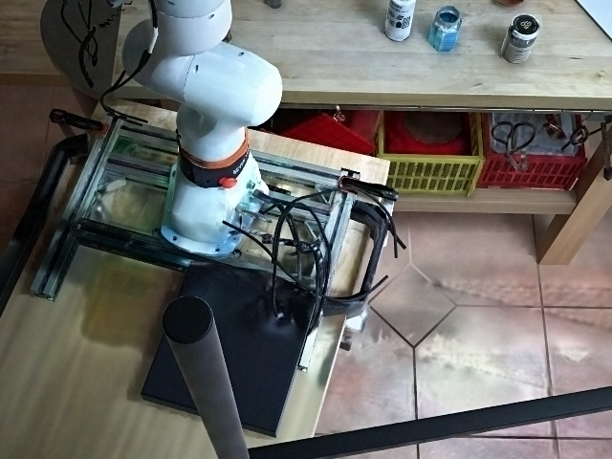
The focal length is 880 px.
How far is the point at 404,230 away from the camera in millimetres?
2548

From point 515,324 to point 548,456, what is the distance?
36.3cm

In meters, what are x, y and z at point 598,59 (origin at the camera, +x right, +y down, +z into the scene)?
(0.563, -0.327, 1.691)

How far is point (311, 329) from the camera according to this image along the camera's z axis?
150.6 cm

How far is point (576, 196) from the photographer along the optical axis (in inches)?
85.63

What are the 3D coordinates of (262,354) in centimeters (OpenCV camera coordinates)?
(-7.3, 20.9, 147.0)

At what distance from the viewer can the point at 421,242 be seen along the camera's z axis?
8.311 ft

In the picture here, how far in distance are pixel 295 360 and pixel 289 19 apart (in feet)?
2.243

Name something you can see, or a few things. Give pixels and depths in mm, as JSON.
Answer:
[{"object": "scissors", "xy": [511, 134], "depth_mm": 1841}, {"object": "white salt container", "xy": [404, 11], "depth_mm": 1624}, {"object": "small blue jar", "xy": [445, 20], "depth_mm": 1692}]

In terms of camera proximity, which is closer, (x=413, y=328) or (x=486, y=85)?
(x=486, y=85)

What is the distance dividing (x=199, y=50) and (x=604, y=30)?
90.3 cm

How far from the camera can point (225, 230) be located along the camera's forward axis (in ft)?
5.059

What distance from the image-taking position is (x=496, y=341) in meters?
2.408

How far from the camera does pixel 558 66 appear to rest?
1.683m

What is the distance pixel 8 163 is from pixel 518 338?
1.576 meters

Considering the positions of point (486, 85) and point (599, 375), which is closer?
point (486, 85)

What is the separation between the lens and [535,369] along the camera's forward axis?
2.376 meters
